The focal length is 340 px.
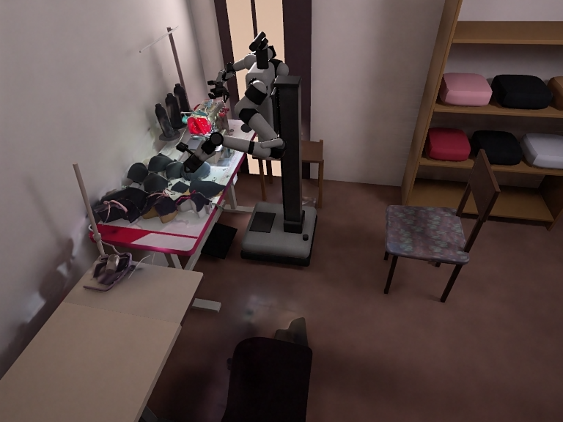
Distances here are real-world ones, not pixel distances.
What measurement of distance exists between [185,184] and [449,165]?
174.1 cm

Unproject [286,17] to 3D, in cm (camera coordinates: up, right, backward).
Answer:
(128.3, 3.2, -226.4)

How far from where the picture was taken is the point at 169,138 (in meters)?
2.04

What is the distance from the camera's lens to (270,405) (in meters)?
1.42

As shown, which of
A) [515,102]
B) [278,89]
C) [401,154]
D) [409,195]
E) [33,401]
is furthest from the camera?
[401,154]

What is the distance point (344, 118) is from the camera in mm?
2672

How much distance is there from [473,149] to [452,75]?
1.752ft

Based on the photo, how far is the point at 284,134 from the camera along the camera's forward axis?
73.99 inches

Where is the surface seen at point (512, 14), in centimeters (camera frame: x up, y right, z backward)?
(115.8, 135.7, -201.3)

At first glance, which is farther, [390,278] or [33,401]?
[390,278]

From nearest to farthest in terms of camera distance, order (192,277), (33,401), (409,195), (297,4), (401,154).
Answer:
(33,401) → (192,277) → (297,4) → (409,195) → (401,154)

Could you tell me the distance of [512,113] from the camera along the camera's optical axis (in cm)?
202.1

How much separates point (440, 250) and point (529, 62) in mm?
1393

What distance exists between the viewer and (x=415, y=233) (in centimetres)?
192.1

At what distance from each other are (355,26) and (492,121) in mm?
1185

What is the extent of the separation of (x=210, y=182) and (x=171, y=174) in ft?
0.76

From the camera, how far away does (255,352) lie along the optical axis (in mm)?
1595

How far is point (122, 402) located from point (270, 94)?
1.44m

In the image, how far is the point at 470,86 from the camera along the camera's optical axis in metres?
2.05

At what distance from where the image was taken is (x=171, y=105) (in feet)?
6.68

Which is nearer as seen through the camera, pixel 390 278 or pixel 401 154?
pixel 390 278

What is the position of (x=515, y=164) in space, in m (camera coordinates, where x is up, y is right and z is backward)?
(0.307, 1.543, -2.253)

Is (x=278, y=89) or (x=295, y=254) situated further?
(x=295, y=254)
